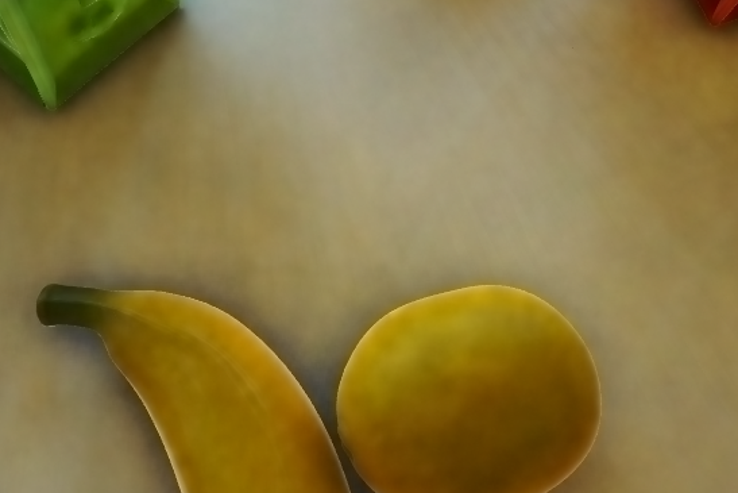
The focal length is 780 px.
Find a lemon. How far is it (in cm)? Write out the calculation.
Location: (428, 395)
Opposite edges: (350, 461), (585, 344)
Apparent size = sqrt((585 - 350)**2 + (461 - 344)**2) = 263 px
True size ~ 5.7 cm
Distance from the camera = focal length * true size / apparent size = 780 * 5.7 / 263 = 16.9 cm
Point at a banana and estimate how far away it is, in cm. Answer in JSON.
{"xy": [255, 450], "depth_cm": 17.4}
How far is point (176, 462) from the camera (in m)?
0.18
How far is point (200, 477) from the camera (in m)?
0.18
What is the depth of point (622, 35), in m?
0.25
